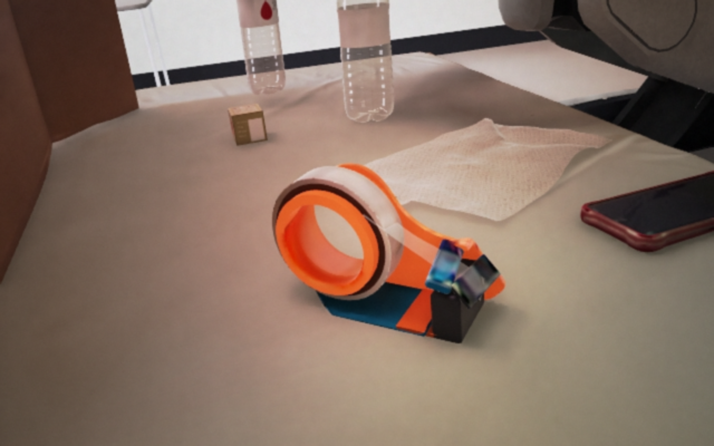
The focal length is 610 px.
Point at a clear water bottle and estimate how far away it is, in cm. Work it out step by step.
Pixel: (359, 54)
Edges: (341, 61), (391, 59)
Apparent span = sqrt((391 - 341)^2 + (61 - 59)^2) = 50 px
True span ≈ 6.8 cm
Distance from the camera = focal length * true span / apparent span = 610 * 6.8 / 50 = 83.0 cm
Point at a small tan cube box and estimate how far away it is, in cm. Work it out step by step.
Pixel: (252, 119)
Edges: (244, 106), (251, 142)
Apparent span = sqrt((251 - 244)^2 + (142 - 106)^2) = 37 px
True span ≈ 5.2 cm
Distance from the camera = focal length * true span / apparent span = 610 * 5.2 / 37 = 85.7 cm
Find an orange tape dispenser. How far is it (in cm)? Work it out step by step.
Pixel: (409, 284)
Edges: (280, 193), (471, 324)
Apparent span = sqrt((471 - 280)^2 + (324 - 193)^2) = 232 px
True span ≈ 15.6 cm
Distance from the camera = focal length * true span / apparent span = 610 * 15.6 / 232 = 41.0 cm
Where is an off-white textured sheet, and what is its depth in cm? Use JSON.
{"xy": [508, 158], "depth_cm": 66.8}
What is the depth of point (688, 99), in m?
1.07
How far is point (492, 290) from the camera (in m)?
0.42
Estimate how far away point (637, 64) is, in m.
0.86
